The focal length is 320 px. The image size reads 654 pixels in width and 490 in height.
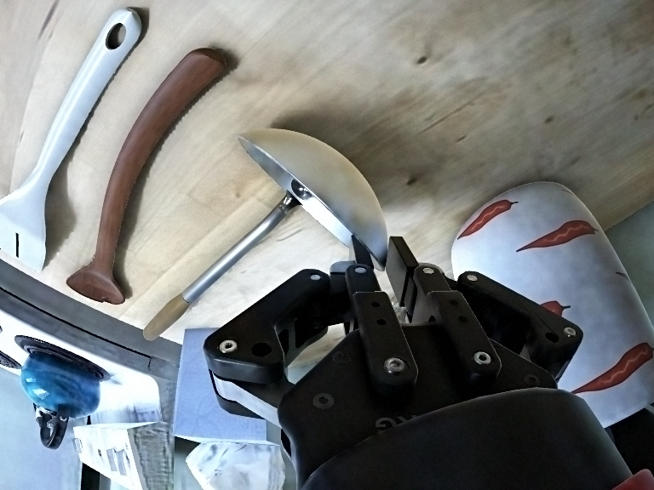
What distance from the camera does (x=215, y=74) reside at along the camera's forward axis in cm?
13.6

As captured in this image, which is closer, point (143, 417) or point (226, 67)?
point (226, 67)

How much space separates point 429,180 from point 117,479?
0.806m

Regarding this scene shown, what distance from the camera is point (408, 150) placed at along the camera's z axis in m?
0.189

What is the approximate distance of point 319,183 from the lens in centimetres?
11.4

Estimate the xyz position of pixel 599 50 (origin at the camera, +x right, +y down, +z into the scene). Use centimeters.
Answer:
(16.8, -12.0, 12.3)

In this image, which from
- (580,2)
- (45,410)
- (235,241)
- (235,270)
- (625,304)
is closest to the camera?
(580,2)

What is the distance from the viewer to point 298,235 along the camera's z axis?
245 millimetres

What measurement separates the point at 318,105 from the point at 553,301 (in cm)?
17.5

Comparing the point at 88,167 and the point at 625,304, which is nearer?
the point at 625,304

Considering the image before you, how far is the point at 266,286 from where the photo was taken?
298mm

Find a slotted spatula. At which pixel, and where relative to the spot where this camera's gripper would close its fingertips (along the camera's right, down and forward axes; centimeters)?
(95, 75), offset (-14.8, -9.4, -5.1)

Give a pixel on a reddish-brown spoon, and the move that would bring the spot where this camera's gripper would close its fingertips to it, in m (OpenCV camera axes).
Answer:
(163, 112), offset (-0.113, -0.074, -0.029)

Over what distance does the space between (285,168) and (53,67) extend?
0.160 metres

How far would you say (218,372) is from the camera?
8.3 centimetres

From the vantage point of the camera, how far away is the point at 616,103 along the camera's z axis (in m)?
0.150

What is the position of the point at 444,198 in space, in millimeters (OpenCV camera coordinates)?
(84, -33, 222)

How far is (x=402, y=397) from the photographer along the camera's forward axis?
0.074 meters

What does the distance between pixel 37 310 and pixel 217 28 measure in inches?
22.46

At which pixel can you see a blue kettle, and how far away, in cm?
(41, 378), 41.7 cm
